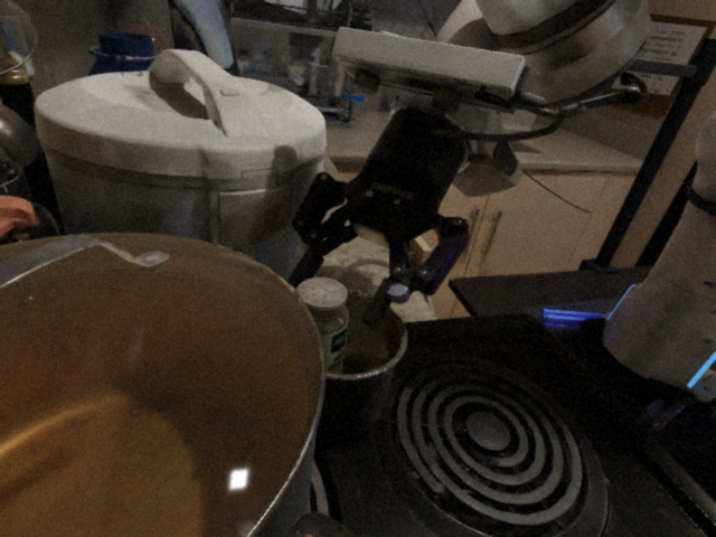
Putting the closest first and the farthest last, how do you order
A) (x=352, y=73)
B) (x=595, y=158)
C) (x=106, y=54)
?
(x=352, y=73) → (x=106, y=54) → (x=595, y=158)

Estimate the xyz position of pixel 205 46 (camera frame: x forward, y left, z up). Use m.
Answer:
(1.151, 0.438, 0.637)

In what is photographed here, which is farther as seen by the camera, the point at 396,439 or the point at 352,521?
the point at 396,439

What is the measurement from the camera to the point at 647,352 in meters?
0.577

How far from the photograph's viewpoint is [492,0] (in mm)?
280

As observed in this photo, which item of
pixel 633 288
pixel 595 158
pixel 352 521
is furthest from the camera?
pixel 595 158

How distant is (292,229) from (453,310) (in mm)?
1350

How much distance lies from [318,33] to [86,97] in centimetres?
113.8

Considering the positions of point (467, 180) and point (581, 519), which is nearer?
point (581, 519)

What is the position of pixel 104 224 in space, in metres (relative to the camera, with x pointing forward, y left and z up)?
(0.334, 0.211, 0.037)

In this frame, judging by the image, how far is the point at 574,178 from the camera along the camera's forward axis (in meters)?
1.445

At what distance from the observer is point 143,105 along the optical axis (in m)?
0.365

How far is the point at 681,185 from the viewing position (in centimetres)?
147.7

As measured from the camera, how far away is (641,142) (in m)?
1.564

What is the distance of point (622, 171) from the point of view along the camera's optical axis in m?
1.475

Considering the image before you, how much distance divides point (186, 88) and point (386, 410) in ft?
1.297

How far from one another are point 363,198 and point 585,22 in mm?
194

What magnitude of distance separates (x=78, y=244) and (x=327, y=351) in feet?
0.617

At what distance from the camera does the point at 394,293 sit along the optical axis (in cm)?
29.3

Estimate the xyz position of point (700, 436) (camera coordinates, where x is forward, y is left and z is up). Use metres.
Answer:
(0.545, -0.466, -0.229)

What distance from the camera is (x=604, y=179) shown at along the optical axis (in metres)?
1.487

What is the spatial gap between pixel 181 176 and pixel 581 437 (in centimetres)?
39.7
